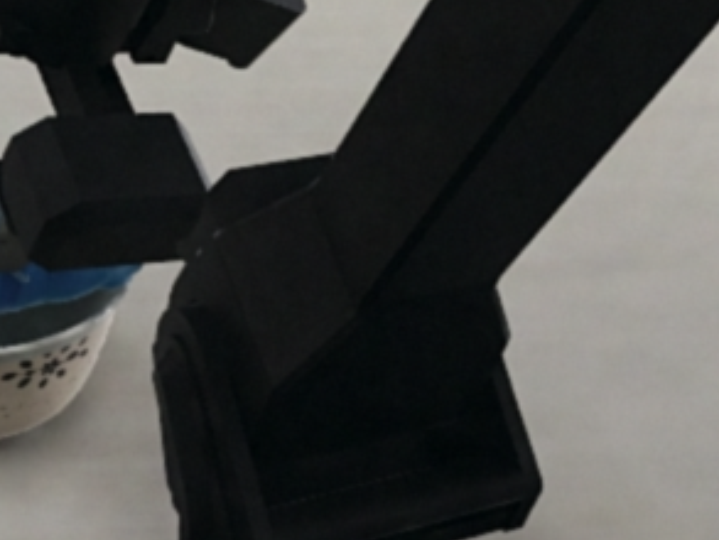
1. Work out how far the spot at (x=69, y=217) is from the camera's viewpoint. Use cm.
About 52.3 centimetres.
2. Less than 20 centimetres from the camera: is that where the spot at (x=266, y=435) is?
Nope.
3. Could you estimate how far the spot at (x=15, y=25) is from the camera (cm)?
About 54.9 centimetres.
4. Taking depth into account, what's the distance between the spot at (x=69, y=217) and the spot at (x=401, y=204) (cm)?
About 16.9 centimetres.
